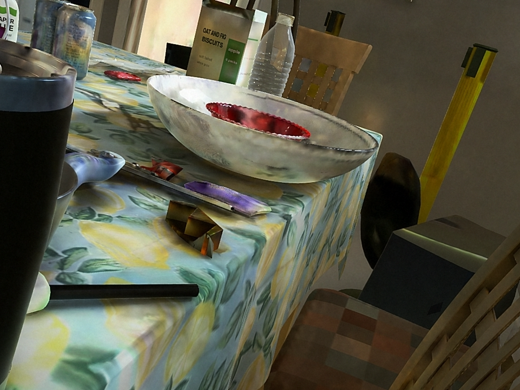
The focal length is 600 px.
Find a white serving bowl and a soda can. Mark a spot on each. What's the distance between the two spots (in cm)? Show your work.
White serving bowl: at (168, 99), depth ≈ 71.9 cm
Soda can: at (80, 22), depth ≈ 102.3 cm
Offset in the image plane ≈ 26.8 cm
Depth offset = 102.3 - 71.9 = 30.4 cm
Total distance = √(offset in the image plane² + depth offset²) = √(26.8² + 30.4²) = 40.5 cm
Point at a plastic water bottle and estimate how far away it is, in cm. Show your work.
Position in the image: (280, 37)
Opposite edges: (256, 53), (292, 63)
Size in pixels = √((292 - 256)² + (63 - 53)²) = 37 px
True size ≈ 6.1 cm
Distance from the camera = focal length × true size / size in pixels = 600 × 6.1 / 37 = 98.9 cm
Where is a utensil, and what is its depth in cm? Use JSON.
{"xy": [94, 164], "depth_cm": 57.4}
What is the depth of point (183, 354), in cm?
46.7
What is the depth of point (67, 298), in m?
0.386
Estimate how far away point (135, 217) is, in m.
0.560
